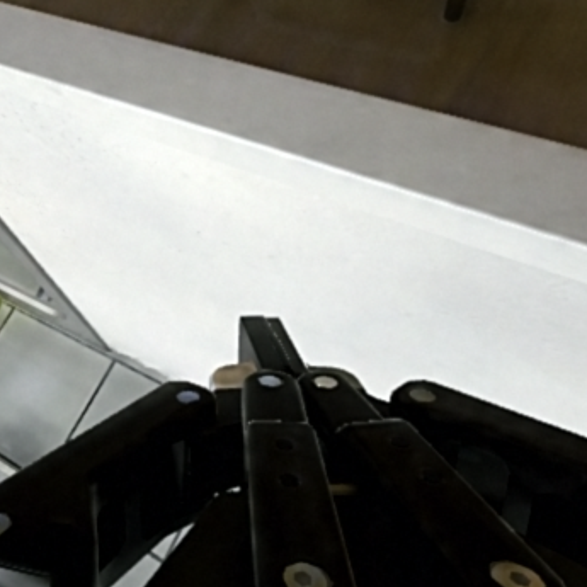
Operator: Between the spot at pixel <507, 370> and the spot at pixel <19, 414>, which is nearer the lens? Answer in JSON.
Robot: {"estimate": "spot at pixel <507, 370>"}
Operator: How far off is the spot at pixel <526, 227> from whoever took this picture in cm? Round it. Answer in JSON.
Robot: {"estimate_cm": 22}
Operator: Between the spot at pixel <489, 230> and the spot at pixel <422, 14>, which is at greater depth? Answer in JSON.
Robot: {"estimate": "spot at pixel <422, 14>"}
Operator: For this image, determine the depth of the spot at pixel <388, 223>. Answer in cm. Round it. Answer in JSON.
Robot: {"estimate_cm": 24}
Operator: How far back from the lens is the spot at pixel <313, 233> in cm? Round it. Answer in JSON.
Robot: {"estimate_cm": 27}
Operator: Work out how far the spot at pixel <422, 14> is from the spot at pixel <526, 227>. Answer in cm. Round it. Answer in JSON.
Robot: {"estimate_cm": 14}
